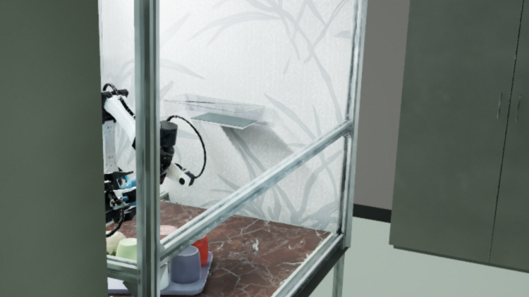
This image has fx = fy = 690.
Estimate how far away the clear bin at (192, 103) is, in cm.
240.8
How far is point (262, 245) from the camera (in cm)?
224.8
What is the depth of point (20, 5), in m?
0.830
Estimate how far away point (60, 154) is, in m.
0.936
